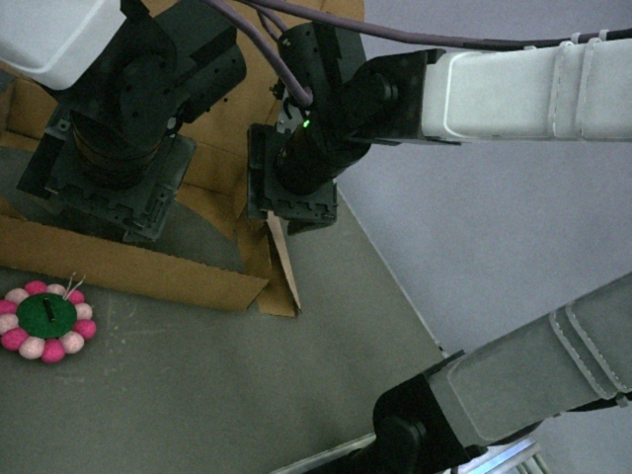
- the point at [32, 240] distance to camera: 37.7 centimetres
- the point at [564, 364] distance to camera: 27.2 centimetres
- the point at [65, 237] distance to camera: 38.0 centimetres
